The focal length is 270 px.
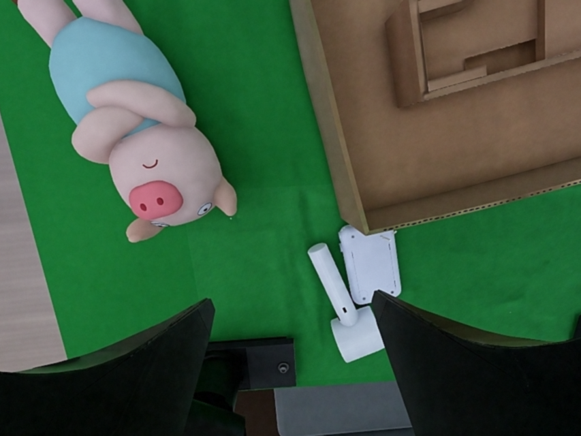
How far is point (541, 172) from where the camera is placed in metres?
0.285

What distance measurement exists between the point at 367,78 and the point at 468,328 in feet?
0.874

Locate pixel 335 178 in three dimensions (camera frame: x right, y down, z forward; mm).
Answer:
(52, -44, 294)

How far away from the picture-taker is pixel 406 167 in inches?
11.82

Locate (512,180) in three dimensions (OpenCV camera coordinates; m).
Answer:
(0.253, -0.043, 0.286)

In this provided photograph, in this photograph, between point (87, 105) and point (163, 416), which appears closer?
point (163, 416)

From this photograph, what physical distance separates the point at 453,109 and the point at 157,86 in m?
0.293

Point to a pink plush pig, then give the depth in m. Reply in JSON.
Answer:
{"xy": [99, 71], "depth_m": 0.205}

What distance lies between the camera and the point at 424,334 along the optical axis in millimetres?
90

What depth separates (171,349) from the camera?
10.1cm

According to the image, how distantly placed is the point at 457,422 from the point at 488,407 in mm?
18

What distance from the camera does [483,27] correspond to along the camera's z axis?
0.235 meters

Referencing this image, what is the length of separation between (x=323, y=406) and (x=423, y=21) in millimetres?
854

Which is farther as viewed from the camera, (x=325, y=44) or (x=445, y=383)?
(x=325, y=44)

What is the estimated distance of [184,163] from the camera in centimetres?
23.1

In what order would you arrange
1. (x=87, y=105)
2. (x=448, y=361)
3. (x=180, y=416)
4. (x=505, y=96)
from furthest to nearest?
(x=505, y=96)
(x=87, y=105)
(x=180, y=416)
(x=448, y=361)

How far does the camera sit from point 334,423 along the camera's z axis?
2.450ft

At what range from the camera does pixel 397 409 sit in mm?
734
